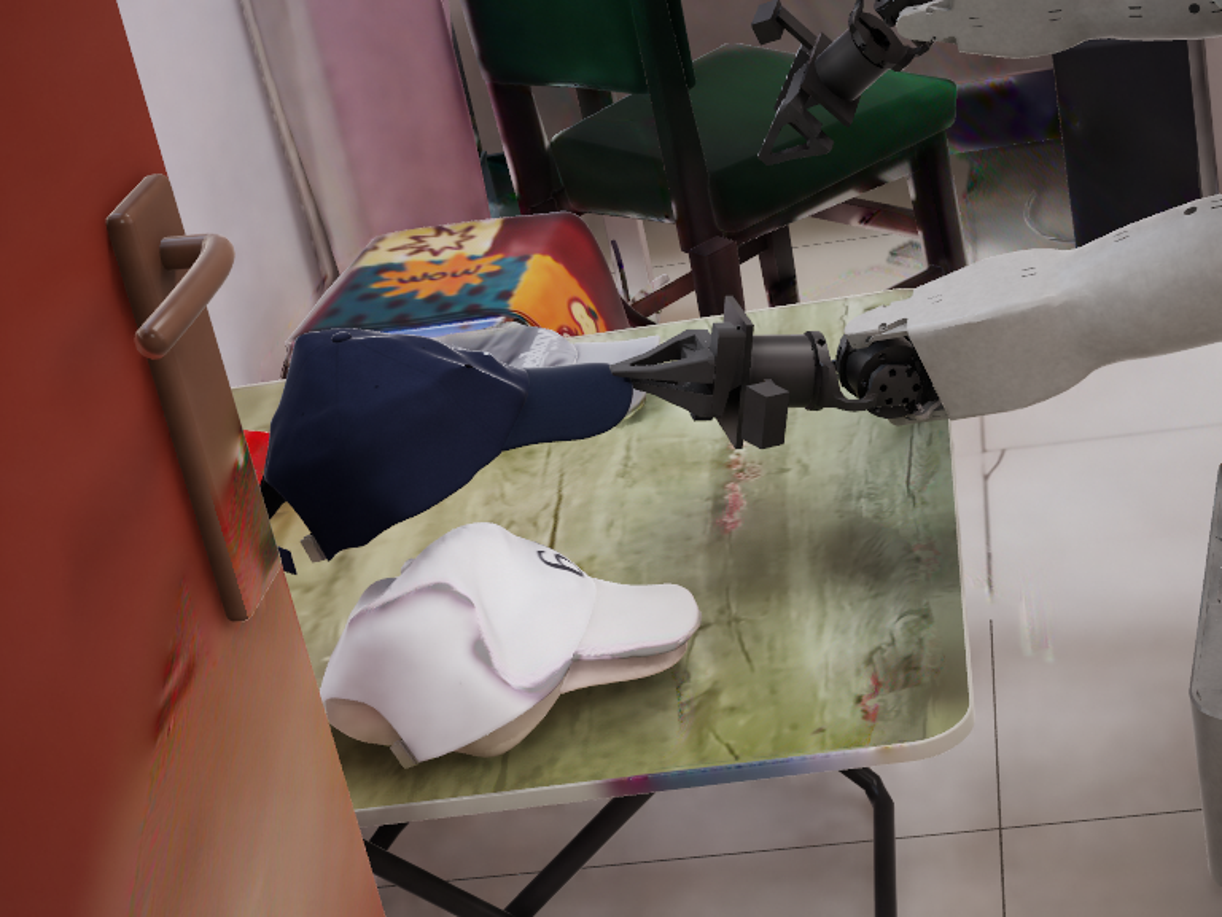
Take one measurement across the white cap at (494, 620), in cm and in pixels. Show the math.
Real size ~ 14.7 cm
Edge pixels: (452, 530), (533, 705)
Size in pixels = sqrt((533 - 452)**2 + (705 - 530)**2) = 193 px
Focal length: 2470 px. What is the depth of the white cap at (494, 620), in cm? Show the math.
Depth = focal length * real size / size in pixels = 2470 * 14.7 / 193 = 188.1 cm
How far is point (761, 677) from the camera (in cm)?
184.1
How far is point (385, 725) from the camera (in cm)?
179.6
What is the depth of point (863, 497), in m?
2.063
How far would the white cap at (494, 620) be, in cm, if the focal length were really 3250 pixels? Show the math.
Depth = focal length * real size / size in pixels = 3250 * 14.7 / 193 = 247.5 cm
